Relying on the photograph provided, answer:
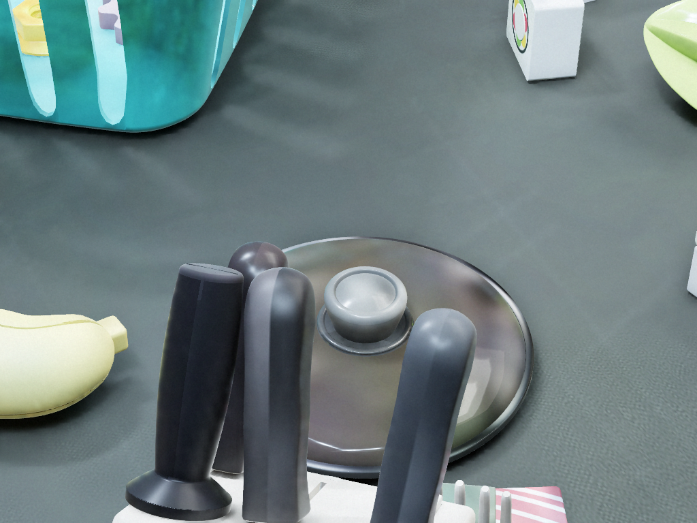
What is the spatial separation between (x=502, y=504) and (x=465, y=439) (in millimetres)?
143

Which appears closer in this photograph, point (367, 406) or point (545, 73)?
point (367, 406)

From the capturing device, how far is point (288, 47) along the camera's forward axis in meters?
0.742

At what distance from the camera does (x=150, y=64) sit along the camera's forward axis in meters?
0.656

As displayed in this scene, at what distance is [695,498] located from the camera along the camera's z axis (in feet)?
1.793

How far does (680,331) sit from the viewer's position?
606 millimetres

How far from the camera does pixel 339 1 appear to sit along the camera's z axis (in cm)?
77.1

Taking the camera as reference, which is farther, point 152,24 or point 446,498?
point 152,24

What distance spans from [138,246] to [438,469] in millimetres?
309

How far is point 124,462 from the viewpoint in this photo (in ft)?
1.822

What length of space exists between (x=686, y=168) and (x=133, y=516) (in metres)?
0.378

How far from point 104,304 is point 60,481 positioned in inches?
3.37

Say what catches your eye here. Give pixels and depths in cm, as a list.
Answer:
- toy sharpening steel (206, 342): 35.8 cm
- toy kitchen knife (280, 457): 36.0 cm

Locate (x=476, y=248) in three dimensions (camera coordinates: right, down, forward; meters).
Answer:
(0.048, -0.005, 0.640)

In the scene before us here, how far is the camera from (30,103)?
2.238ft

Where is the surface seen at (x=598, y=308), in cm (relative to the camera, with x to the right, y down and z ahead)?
(9.1, 1.7, 61.5)

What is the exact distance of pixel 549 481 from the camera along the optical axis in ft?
1.808

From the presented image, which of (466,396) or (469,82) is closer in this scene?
(466,396)
